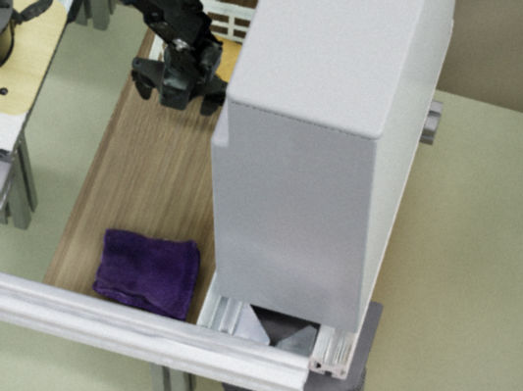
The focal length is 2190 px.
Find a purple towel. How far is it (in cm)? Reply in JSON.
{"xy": [174, 272], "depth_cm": 230.3}
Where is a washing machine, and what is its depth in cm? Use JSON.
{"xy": [306, 151], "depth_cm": 192.0}
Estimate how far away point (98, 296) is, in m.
2.30
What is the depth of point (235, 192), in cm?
203.6
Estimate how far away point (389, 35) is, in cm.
190.4
